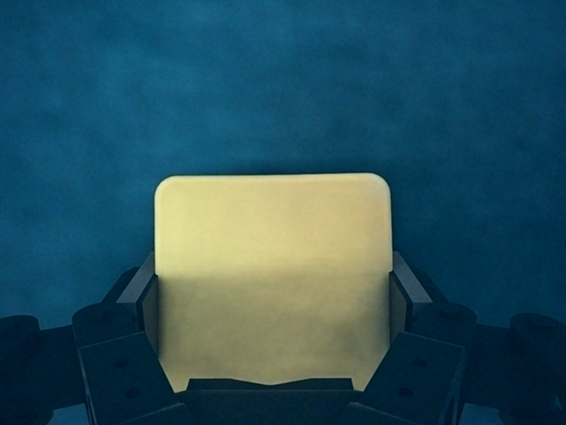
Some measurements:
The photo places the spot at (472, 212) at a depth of 171 mm.
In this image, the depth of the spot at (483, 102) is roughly 172 mm.
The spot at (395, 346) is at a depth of 89 mm.
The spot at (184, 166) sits 172 mm from the camera.
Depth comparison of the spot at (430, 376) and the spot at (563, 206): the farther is the spot at (563, 206).
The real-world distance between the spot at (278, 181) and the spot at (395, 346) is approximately 61 mm.
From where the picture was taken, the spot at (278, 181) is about 135 mm away.
